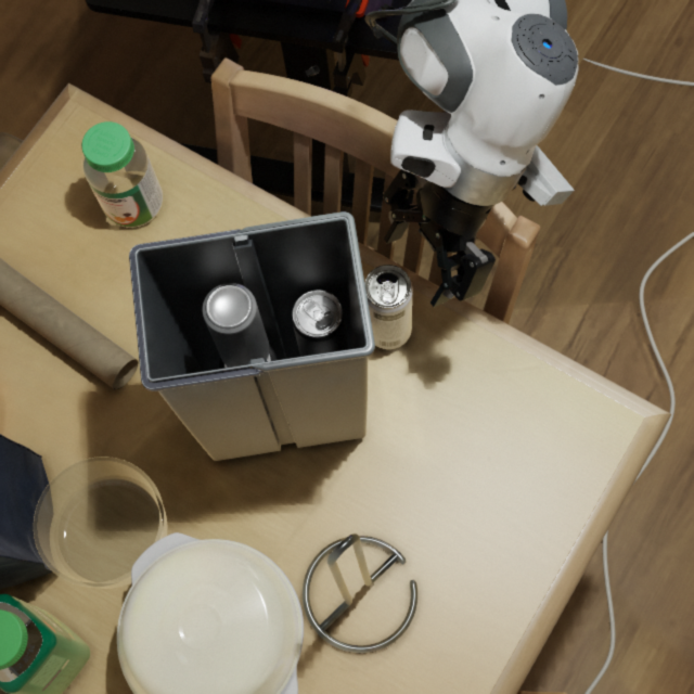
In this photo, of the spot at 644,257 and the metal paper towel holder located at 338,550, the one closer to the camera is the metal paper towel holder located at 338,550.
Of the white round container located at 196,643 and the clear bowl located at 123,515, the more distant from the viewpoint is the clear bowl.
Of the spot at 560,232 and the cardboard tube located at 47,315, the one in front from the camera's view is the cardboard tube located at 47,315.
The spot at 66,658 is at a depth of four feet.
